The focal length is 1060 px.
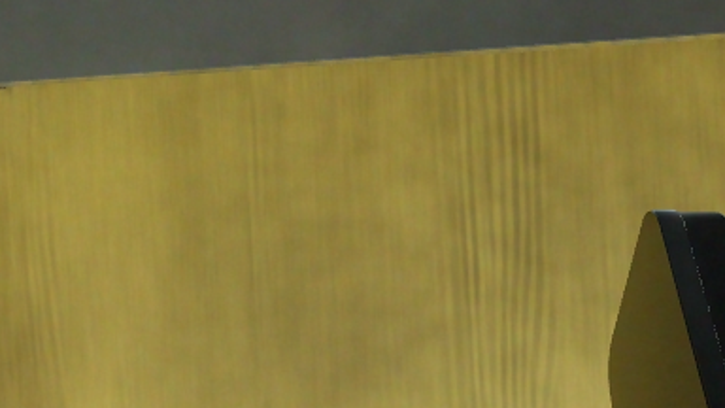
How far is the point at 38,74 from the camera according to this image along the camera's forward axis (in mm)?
481

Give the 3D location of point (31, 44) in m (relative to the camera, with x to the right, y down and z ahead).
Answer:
(-0.151, -0.073, 0.482)

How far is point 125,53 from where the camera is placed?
1.558 feet

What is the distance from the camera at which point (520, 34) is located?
1.468ft

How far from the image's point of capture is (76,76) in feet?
1.570

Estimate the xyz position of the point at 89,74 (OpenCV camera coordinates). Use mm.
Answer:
(-123, -58, 478)

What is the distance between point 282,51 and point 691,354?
407 millimetres

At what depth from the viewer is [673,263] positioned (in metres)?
0.073

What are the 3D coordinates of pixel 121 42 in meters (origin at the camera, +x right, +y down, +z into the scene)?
(-0.108, -0.073, 0.475)

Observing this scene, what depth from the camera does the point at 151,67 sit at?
47.3cm

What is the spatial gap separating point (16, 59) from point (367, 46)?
162mm

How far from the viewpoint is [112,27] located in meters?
0.476

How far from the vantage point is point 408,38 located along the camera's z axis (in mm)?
455

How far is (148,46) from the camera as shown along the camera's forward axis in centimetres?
47.3
